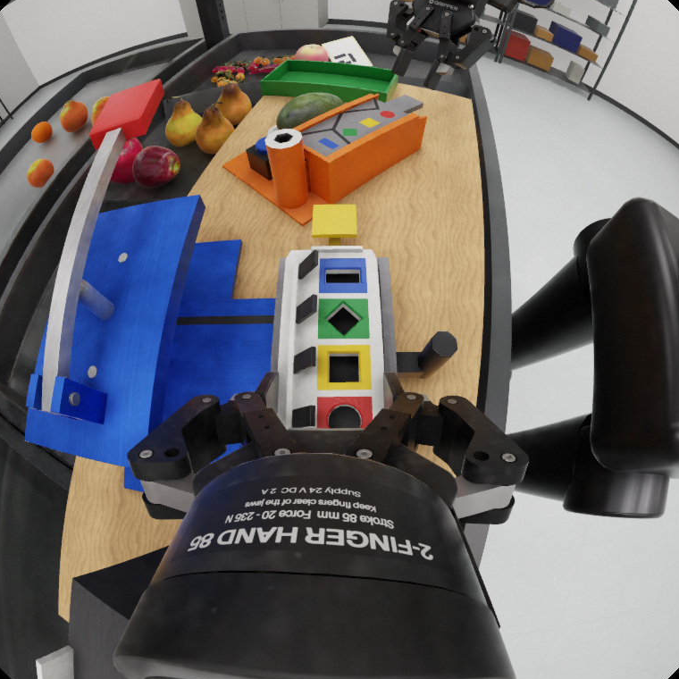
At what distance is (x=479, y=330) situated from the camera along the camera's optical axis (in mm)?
282

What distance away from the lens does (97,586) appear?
0.092 metres

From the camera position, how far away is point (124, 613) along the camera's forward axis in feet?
0.276

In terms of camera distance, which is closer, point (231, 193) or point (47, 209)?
point (231, 193)

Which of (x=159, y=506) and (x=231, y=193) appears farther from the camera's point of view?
(x=231, y=193)

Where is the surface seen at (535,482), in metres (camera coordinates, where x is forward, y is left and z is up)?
(0.320, -0.238, -0.173)

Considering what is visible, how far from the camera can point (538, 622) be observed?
790 millimetres

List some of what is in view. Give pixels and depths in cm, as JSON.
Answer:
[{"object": "dark red apple", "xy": [154, 172], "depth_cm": 42.7}, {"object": "orange holder", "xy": [290, 162], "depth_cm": 26.8}, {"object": "orange brown pear", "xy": [205, 138], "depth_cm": 45.8}, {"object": "large orange-red fruit", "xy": [79, 115], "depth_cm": 57.1}, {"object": "white cover", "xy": [313, 409], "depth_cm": 16.3}, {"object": "yellow pear", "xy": [187, 123], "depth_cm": 47.5}]

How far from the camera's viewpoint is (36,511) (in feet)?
0.917

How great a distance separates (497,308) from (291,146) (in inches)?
10.10

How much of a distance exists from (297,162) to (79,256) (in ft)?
0.713

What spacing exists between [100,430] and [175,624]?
0.143 m

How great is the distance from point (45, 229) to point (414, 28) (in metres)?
0.630

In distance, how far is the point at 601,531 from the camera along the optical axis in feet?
2.993

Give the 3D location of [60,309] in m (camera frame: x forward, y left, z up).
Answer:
(0.111, 0.129, 0.014)

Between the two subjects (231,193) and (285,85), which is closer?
(231,193)

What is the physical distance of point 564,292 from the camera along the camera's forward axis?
36.5 centimetres

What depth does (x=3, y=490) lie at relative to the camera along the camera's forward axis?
282 millimetres
